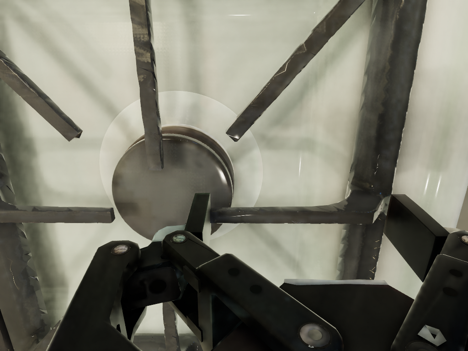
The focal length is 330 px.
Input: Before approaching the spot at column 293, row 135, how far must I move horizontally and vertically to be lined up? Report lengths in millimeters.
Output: 5 right and 24 up
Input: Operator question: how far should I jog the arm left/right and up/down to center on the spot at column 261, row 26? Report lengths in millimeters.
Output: 16 left and 84 up
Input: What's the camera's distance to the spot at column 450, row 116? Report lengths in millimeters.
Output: 163
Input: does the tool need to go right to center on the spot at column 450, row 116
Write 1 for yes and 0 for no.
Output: 1
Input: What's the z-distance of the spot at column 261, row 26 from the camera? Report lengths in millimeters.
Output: 177
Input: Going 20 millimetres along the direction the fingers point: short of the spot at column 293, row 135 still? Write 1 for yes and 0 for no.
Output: 1
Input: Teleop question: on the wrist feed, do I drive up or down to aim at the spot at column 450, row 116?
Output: up
